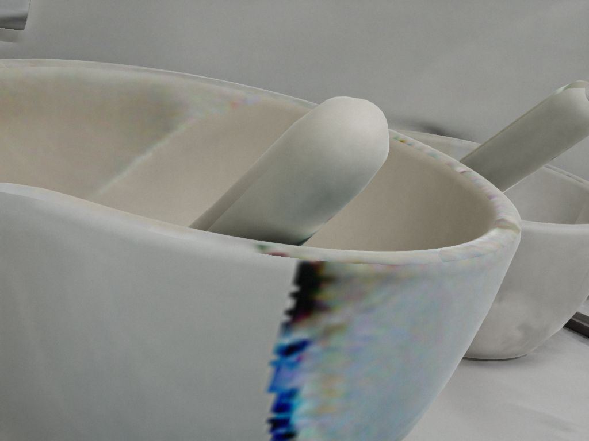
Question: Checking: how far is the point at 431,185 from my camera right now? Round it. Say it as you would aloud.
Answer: forty centimetres

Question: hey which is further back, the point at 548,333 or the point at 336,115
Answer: the point at 548,333

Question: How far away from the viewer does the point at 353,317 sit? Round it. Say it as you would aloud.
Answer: twenty-nine centimetres

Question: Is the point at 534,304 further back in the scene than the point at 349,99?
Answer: yep

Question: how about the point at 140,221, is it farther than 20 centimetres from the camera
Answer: yep

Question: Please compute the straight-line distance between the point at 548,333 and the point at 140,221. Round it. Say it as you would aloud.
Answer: twenty-six centimetres

